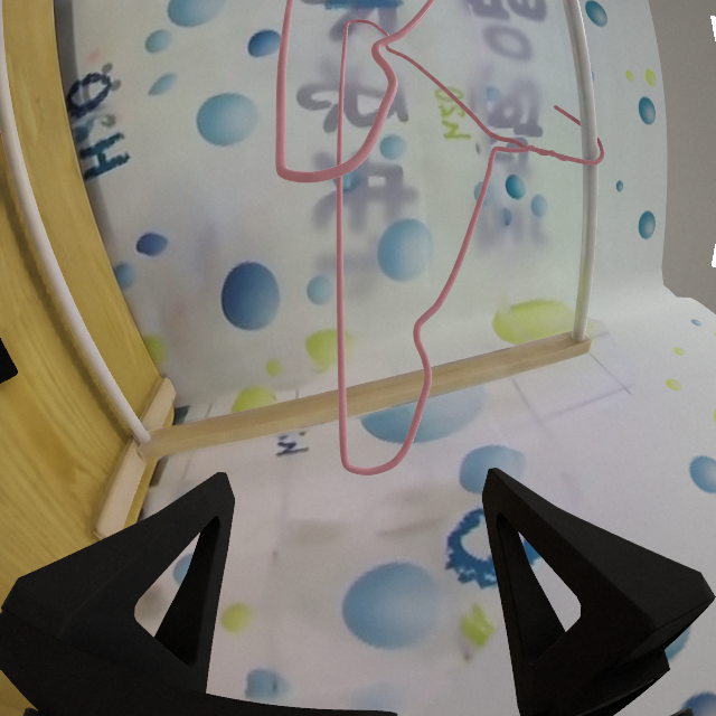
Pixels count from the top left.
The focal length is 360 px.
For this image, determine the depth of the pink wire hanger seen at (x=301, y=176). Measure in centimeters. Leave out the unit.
10.3
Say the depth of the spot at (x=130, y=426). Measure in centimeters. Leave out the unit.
27.7
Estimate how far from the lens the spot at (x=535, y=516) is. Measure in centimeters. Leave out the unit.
7.4
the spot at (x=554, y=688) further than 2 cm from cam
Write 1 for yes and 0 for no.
1
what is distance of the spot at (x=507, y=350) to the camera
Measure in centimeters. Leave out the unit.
31.1
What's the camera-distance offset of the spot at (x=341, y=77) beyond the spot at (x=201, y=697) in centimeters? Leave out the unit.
19.6
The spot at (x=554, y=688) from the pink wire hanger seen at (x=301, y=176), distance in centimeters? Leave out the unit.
15.6
